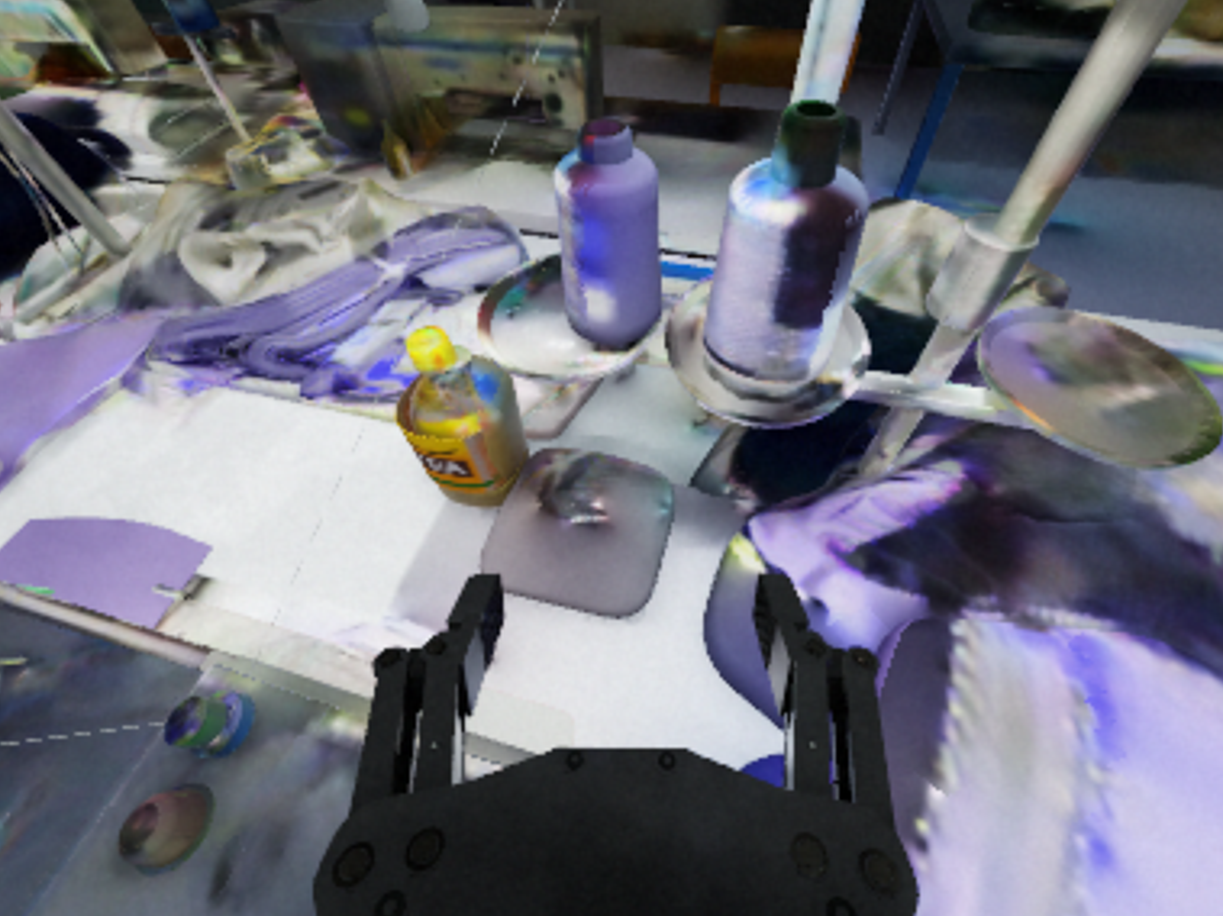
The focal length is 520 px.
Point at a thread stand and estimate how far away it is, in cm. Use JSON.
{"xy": [1043, 375], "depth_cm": 31.1}
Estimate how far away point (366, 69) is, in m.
0.922
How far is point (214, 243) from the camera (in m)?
0.729
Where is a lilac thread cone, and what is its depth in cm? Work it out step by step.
Position in the image: (608, 285)
Opposite edges: (603, 119), (613, 344)
Apparent span = √((613 - 603)² + (344 - 119)²) = 225 px
Physical span ≈ 12.0 cm
Depth = focal length × physical span / apparent span = 520 × 12.0 / 225 = 27.7 cm
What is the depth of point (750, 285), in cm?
24.9
